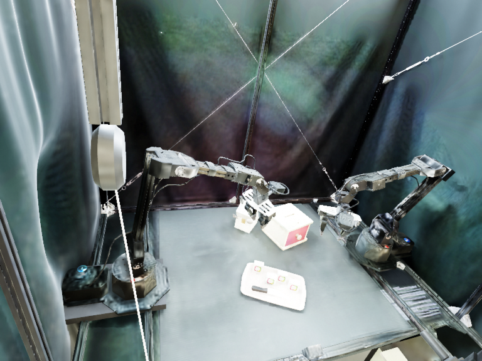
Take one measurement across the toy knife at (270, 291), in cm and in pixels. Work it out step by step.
Physical size ≈ 12.2 cm
Edge pixels: (251, 286), (286, 295)
Size in pixels = √((286 − 251)² + (295 − 286)²) = 36 px
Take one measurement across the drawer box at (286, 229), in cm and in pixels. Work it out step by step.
Physical size ≈ 18.4 cm
Edge pixels: (275, 243), (301, 211)
Size in pixels = √((301 − 275)² + (243 − 211)²) = 41 px
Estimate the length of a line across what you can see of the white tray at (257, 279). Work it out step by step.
Physical size ≈ 22.9 cm
Edge pixels: (242, 277), (306, 294)
Size in pixels = √((306 − 242)² + (294 − 277)²) = 66 px
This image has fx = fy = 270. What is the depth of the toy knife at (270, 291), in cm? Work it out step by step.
Depth = focal length × physical size / size in pixels = 270 × 12.2 / 36 = 91.5 cm
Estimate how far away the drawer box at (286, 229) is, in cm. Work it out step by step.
Depth = focal length × physical size / size in pixels = 270 × 18.4 / 41 = 121.2 cm
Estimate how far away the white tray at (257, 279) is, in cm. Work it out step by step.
Depth = focal length × physical size / size in pixels = 270 × 22.9 / 66 = 93.7 cm
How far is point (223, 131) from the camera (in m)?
1.17
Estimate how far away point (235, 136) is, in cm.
119.5
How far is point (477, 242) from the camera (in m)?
0.91
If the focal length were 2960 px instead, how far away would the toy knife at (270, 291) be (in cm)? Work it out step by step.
Depth = focal length × physical size / size in pixels = 2960 × 12.2 / 36 = 1003.1 cm
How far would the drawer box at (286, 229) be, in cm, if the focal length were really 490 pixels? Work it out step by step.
Depth = focal length × physical size / size in pixels = 490 × 18.4 / 41 = 219.9 cm
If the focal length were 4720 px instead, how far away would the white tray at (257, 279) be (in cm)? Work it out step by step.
Depth = focal length × physical size / size in pixels = 4720 × 22.9 / 66 = 1637.7 cm
